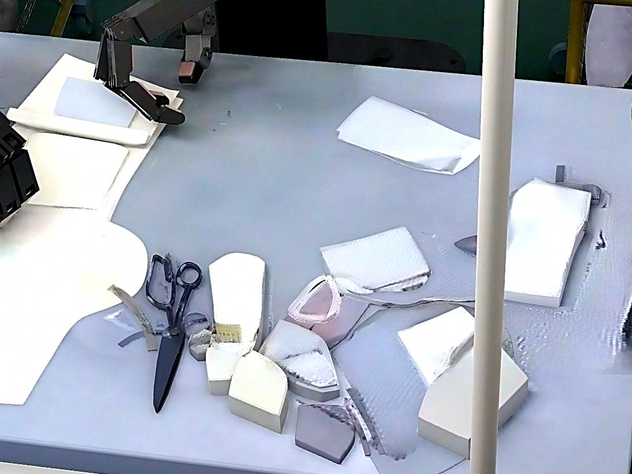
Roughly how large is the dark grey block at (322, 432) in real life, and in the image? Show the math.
Actual size: about 6.7 cm
Endpoints: (295, 429), (354, 436)
Apparent size = sqrt((354 - 295)^2 + (436 - 429)^2) = 59 px
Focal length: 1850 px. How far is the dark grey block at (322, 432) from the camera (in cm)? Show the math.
Distance = focal length * actual size / apparent size = 1850 * 6.7 / 59 = 210.1 cm
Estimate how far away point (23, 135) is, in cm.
244.7
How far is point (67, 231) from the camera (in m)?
2.317
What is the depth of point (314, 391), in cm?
211.1
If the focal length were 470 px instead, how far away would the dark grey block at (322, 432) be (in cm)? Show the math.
Distance = focal length * actual size / apparent size = 470 * 6.7 / 59 = 53.4 cm
